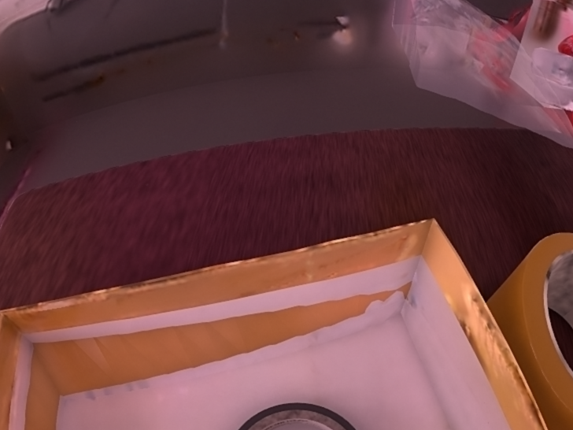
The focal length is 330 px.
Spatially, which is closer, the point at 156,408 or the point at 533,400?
the point at 533,400

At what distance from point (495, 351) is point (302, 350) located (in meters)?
0.090

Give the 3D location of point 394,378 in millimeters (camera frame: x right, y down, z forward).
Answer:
(52, 78, 139)

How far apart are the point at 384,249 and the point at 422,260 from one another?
0.078 feet

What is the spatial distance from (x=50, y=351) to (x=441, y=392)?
0.205 meters

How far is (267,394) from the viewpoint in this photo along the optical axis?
0.452 ft

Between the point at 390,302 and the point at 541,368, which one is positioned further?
the point at 390,302

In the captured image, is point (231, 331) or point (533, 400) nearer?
point (533, 400)

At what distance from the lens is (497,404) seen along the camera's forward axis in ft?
0.310

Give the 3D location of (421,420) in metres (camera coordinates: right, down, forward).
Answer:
(0.063, 0.094, 0.123)

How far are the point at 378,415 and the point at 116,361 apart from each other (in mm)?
132

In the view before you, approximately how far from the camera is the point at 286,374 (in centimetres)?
14.4

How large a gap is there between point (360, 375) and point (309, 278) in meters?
0.055

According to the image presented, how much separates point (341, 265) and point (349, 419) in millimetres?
71

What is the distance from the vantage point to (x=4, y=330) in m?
0.121

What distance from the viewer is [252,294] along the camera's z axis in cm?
13.9

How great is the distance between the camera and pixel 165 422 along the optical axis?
0.128 m

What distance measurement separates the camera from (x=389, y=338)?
15.3 centimetres

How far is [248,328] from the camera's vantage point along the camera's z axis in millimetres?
148

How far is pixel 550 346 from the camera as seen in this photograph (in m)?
0.092

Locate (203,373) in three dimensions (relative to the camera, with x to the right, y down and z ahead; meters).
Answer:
(-0.042, 0.077, 0.145)
